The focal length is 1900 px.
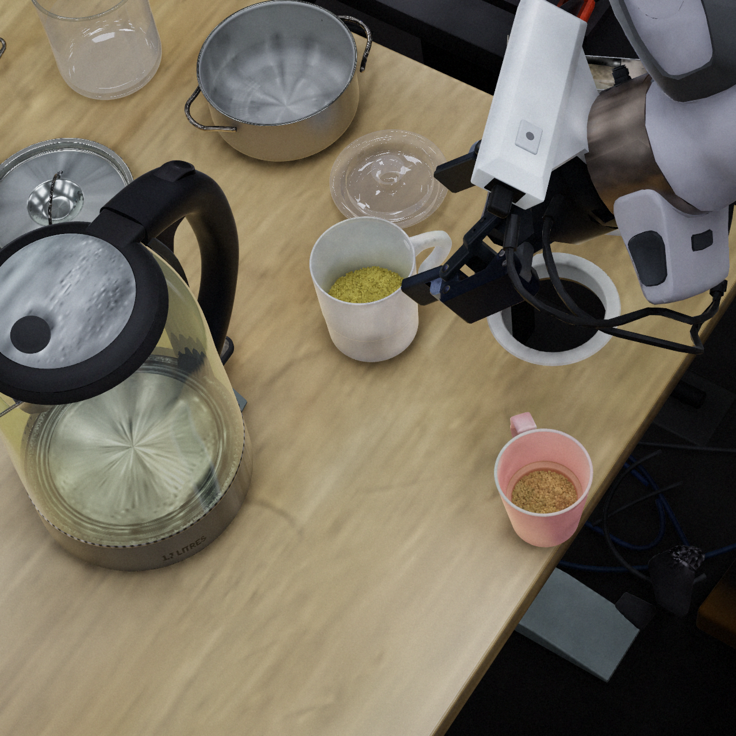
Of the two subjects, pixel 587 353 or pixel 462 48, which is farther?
pixel 462 48

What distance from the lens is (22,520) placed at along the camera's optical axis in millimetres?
1301

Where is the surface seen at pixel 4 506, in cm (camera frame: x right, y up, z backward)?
(-25.0, -9.5, -130.8)

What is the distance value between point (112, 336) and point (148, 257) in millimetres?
59

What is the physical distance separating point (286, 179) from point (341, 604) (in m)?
0.350

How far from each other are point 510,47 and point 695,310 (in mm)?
327

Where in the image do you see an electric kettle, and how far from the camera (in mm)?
(98, 432), 1122 mm

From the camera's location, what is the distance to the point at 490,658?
1230 millimetres

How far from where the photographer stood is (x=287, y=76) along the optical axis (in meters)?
1.475

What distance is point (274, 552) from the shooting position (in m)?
1.270

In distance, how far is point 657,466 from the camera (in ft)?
6.910

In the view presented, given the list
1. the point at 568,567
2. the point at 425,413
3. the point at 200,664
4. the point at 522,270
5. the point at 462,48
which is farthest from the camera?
the point at 568,567

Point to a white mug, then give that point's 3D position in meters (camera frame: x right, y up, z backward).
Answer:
(349, 252), at (-0.013, 0.081, -1.329)

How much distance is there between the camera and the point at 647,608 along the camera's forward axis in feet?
6.549

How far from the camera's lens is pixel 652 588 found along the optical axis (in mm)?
2033

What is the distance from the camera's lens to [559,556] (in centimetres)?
126.5

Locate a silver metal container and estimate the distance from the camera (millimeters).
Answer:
(302,89), 1467 millimeters

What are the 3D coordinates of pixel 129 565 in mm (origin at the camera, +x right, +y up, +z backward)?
(-159, -131, -1262)

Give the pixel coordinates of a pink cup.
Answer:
(529, 455)

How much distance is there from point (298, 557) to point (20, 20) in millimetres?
541

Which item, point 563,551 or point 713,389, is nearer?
point 563,551

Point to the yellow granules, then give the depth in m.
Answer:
[367,280], 1.341 m
